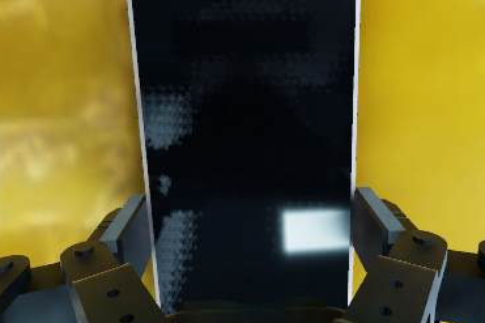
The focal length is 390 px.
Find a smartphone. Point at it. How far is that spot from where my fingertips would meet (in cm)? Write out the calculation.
Where the fingertips would meet: at (251, 212), depth ≈ 15.1 cm
Smartphone: at (213, 55), depth ≈ 12.7 cm
Forward = object depth − fingertip depth = 12.7 − 15.1 = -2.4 cm
Right of the fingertips ≈ -1.3 cm
Down from the fingertips ≈ -5.6 cm
Distance = √(forward² + right² + down²) = √((-2.4)² + (-1.3)² + (-5.6)²) = 6.2 cm
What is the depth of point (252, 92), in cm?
12.9
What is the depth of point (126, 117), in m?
0.156
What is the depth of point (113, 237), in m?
0.113
